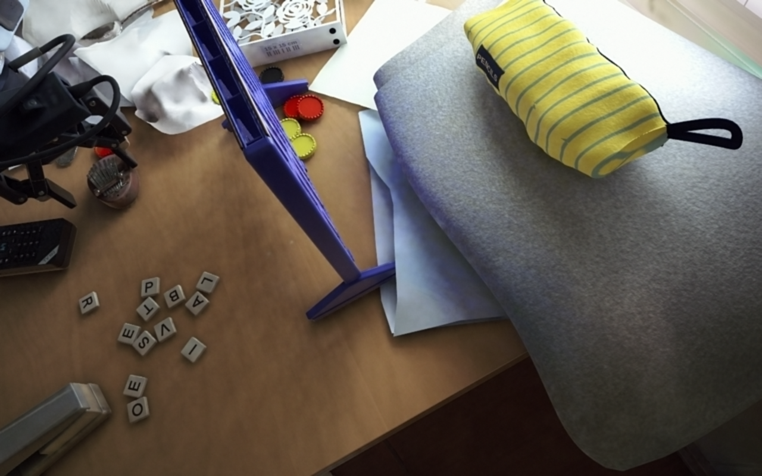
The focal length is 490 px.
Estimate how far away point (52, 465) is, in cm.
45.8
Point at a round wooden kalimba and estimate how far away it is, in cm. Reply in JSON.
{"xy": [125, 190], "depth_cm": 55.0}
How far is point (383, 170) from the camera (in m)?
0.503
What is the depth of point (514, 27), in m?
0.384
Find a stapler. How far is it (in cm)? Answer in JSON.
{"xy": [50, 417], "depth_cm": 43.1}
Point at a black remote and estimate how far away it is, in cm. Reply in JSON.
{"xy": [16, 257], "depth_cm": 52.9}
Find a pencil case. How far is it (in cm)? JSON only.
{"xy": [562, 99], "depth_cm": 34.3}
